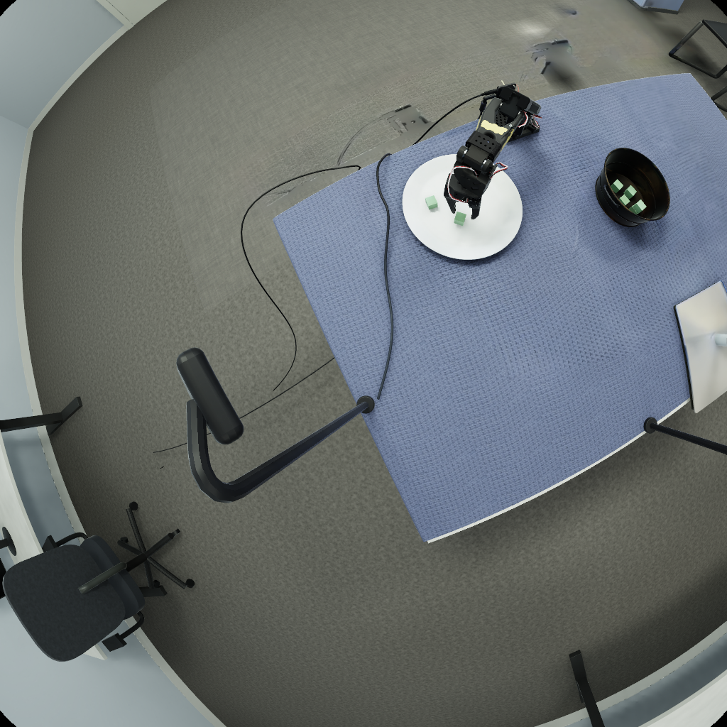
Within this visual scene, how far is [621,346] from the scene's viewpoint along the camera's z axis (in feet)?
1.914

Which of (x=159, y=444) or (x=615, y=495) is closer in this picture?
(x=615, y=495)

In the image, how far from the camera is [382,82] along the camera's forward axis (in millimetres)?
1396

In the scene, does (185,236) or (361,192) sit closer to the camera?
(361,192)

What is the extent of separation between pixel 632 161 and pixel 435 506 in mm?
880

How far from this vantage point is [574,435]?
1.990 feet

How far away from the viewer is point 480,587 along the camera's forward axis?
133.8 cm

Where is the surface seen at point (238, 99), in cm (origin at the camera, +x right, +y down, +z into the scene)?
(-75.2, -158.2, 156.2)

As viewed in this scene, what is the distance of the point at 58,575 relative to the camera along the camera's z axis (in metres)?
0.887

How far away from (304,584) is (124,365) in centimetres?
159.0

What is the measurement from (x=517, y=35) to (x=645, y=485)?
100.09 inches

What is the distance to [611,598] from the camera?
1.192m

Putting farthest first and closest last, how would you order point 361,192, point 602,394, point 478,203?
point 361,192
point 602,394
point 478,203

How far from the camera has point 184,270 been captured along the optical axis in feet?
5.289

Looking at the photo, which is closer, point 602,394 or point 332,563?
point 602,394

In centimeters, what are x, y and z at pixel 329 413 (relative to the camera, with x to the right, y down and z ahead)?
(-14.7, 21.4, 146.5)

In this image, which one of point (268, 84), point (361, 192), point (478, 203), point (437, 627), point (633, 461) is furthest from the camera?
point (268, 84)

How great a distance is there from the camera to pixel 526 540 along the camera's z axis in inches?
51.16

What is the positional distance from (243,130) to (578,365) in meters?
1.955

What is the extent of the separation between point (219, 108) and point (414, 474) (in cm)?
223.3

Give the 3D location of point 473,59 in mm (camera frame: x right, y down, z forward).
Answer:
(594, -1646, 1297)

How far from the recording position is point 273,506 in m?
1.527

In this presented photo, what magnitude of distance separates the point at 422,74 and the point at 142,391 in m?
2.313
